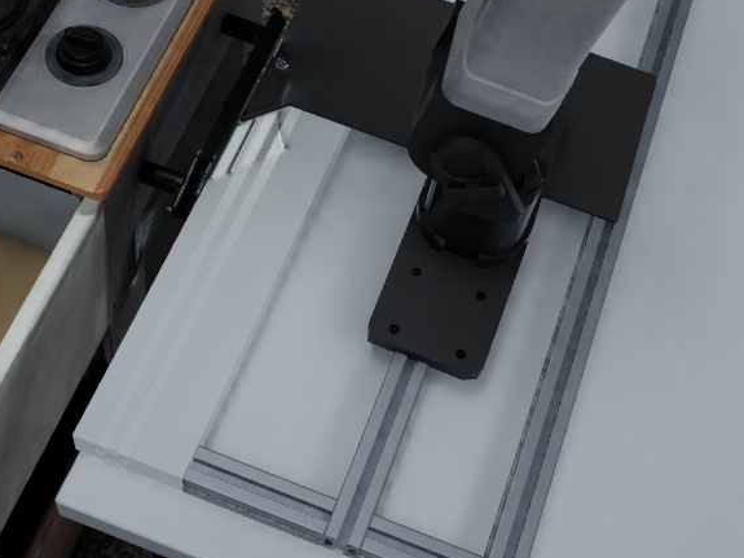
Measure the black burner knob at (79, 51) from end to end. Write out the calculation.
Physical span: about 3.5 cm
Edges: (55, 51), (112, 51)
Span in the image = 112 - 55 = 57 px
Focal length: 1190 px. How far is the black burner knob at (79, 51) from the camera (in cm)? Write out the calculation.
Distance = focal length * physical span / span in the image = 1190 * 3.5 / 57 = 73.1 cm
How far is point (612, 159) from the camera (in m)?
0.764
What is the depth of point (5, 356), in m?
0.696
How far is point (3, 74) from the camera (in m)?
0.750
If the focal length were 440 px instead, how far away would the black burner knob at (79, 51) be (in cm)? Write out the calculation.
Distance = focal length * physical span / span in the image = 440 * 3.5 / 57 = 27.0 cm
